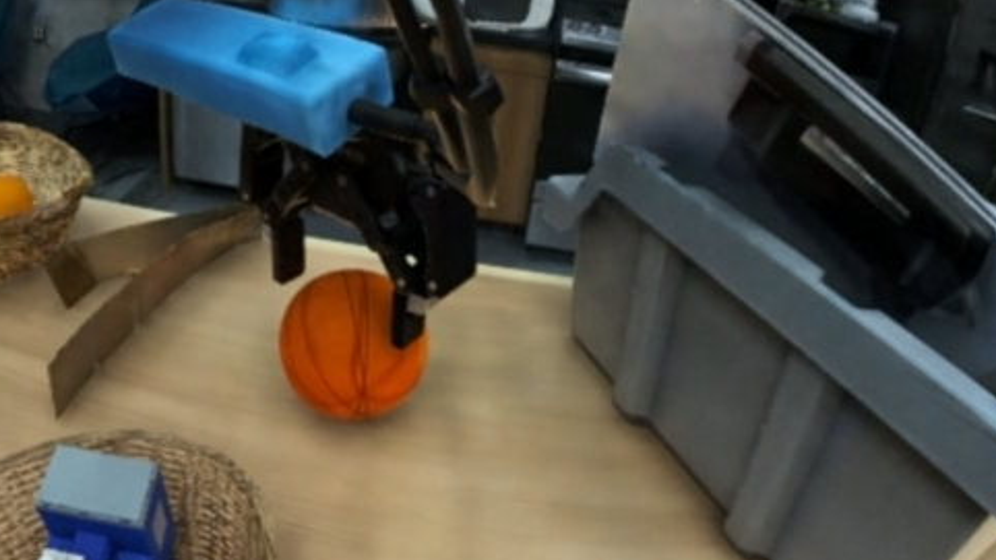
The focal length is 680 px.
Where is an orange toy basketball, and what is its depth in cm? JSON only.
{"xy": [360, 358], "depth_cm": 33.8}
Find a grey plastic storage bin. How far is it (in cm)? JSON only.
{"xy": [722, 368], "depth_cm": 34.0}
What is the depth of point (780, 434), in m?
0.29
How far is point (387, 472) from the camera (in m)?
0.34
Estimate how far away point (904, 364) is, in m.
0.22
